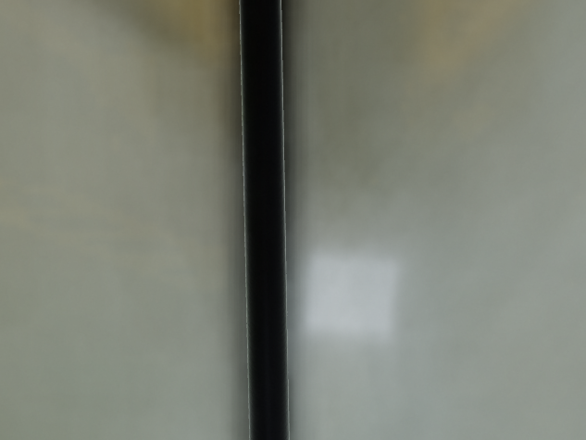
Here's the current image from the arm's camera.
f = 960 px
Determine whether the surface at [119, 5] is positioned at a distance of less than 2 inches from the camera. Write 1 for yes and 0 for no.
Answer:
0
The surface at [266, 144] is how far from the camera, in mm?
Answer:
About 111 millimetres
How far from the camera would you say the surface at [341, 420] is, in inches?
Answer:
About 5.7 inches
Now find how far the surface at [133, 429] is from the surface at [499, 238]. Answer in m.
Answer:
About 0.063 metres
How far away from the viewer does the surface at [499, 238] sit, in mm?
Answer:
About 123 millimetres
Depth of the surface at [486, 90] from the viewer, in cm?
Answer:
About 11.1 centimetres
